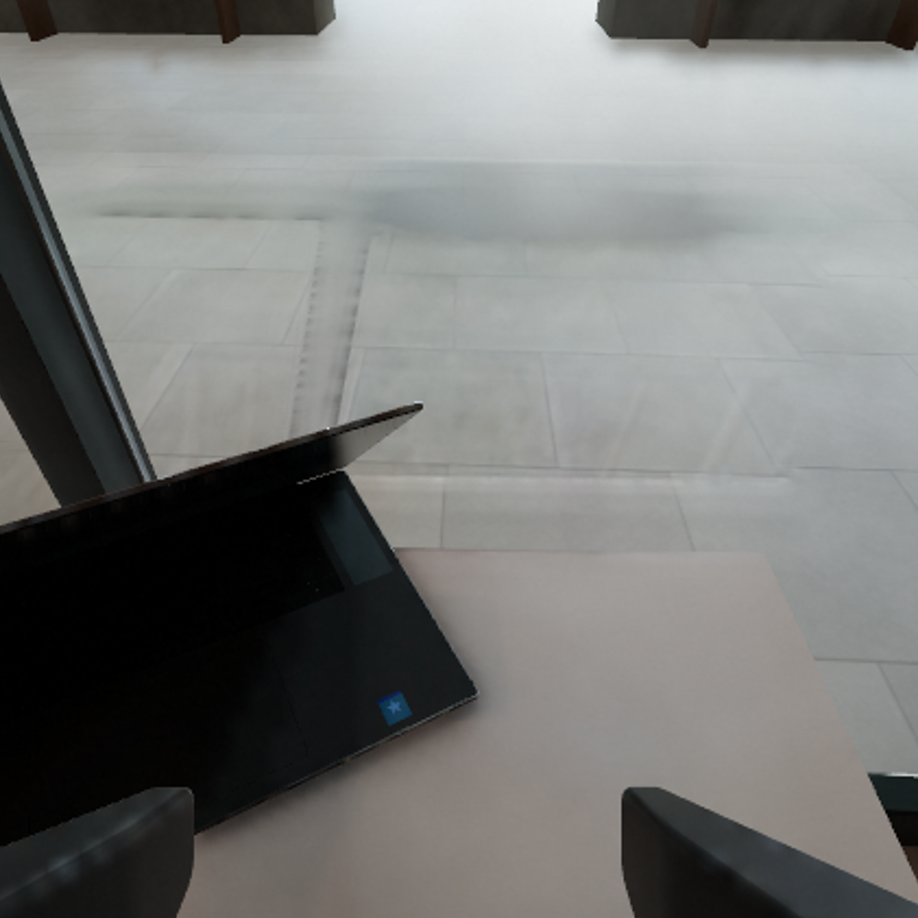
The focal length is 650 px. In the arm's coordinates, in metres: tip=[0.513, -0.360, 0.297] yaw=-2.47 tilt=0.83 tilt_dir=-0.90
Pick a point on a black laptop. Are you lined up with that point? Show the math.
Black laptop: at (149, 683)
Spot straight below the gripper: below the picture
Error right in the picture ≈ -0.186 m
Error up in the picture ≈ 0.192 m
Picture right, in the arm's axes = (cos(yaw), sin(yaw)) = (cos(-2.47), sin(-2.47)) = (-0.783, -0.622)
Picture up, in the arm's axes = (-sin(yaw), cos(yaw)) = (0.622, -0.783)
Move = error right · picture right + error up · picture up = -0.186 · (-0.783, -0.622) + 0.192 · (0.622, -0.783) = (0.265, -0.035) m
New position = tip + move = (0.513, -0.360) + (0.265, -0.035) = (0.778, -0.395) m
Distance to move = √(0.265² + (-0.035)²) = 0.267 m
Lined up (within 0.02 m)? 0.267 ≥ 0.02, so no
